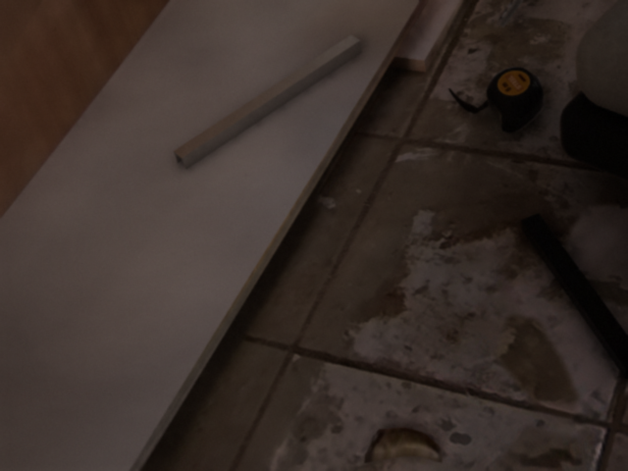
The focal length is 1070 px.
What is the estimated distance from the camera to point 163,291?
3.284ft

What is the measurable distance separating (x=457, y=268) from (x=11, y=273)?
17.40 inches

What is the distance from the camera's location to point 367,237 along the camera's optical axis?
43.34 inches

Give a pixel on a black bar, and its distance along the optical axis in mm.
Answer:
[571,285], 989 mm

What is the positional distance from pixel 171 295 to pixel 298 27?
0.41m

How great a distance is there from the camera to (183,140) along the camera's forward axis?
114.5 cm

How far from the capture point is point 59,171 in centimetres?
115.1

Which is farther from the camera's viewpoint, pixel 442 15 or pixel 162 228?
pixel 442 15

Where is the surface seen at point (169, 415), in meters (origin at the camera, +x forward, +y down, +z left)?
(0.912, 0.154, 0.124)

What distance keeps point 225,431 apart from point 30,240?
29.3 cm

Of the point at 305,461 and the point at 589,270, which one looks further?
the point at 589,270

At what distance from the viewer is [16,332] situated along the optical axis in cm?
100.2

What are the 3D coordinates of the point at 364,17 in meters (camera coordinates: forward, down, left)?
(1.234, -0.253, -0.058)

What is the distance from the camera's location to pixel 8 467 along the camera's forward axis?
0.90 meters

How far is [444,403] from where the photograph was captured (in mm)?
947

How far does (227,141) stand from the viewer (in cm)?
112.8

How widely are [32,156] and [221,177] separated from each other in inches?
8.45

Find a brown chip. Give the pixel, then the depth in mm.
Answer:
(402, 442), 920 mm

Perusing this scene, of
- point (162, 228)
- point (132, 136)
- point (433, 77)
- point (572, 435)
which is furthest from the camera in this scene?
point (433, 77)
